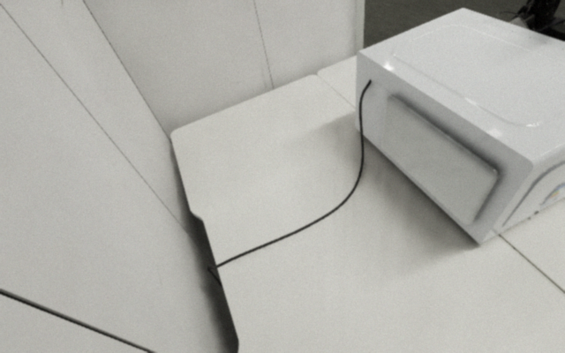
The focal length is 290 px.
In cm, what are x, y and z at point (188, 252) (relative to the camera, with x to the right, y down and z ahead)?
(-24.6, 20.0, 76.9)

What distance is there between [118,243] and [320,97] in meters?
0.811

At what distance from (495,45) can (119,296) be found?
2.648 ft

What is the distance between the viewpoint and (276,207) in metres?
0.758

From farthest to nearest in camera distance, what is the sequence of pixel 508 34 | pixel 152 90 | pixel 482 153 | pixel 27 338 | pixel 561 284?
pixel 152 90 → pixel 508 34 → pixel 561 284 → pixel 482 153 → pixel 27 338

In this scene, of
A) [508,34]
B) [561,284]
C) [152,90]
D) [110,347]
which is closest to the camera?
[110,347]

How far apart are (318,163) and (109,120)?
519 millimetres

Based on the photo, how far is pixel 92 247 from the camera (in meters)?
0.345

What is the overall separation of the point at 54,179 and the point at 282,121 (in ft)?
2.380

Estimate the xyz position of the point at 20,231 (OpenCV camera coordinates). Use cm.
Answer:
(-22.3, 4.7, 25.1)

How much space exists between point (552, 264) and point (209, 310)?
0.725 meters

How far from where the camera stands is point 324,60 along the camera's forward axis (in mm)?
1141

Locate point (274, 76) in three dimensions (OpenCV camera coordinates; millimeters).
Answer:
(-31, -373, 1093)

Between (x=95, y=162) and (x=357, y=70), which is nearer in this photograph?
(x=95, y=162)

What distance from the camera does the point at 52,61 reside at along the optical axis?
47.9cm

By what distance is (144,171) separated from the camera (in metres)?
0.704

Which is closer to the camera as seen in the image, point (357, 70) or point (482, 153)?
point (482, 153)

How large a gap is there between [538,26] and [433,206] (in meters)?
0.613

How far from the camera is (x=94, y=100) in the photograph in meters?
0.583

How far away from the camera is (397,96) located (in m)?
0.638

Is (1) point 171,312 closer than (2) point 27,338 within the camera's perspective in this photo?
No

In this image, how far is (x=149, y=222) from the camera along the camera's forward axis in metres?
0.581

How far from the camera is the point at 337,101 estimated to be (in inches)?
39.46
